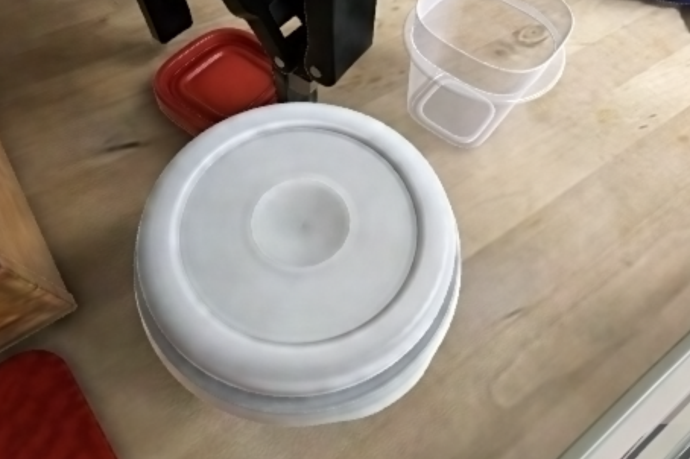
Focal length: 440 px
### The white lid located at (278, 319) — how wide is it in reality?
80 mm

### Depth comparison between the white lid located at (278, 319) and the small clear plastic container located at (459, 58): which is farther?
The small clear plastic container

